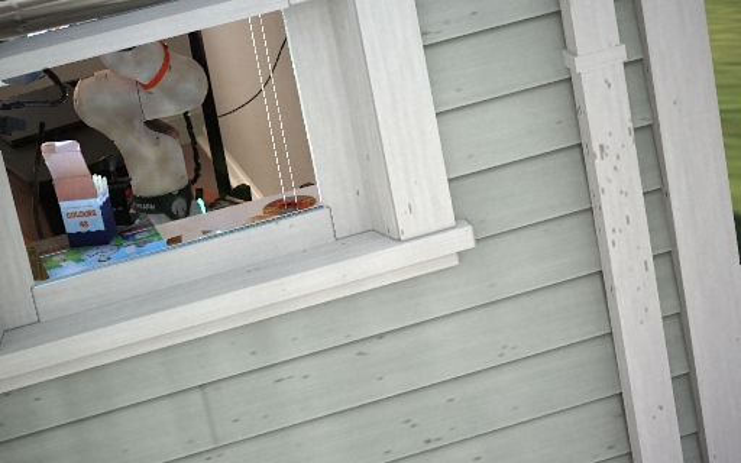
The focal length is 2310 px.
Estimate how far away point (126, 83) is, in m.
4.364
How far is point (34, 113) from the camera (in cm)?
490.8
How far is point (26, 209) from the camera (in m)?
4.699
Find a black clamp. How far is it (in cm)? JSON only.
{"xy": [116, 187], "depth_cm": 392.3}
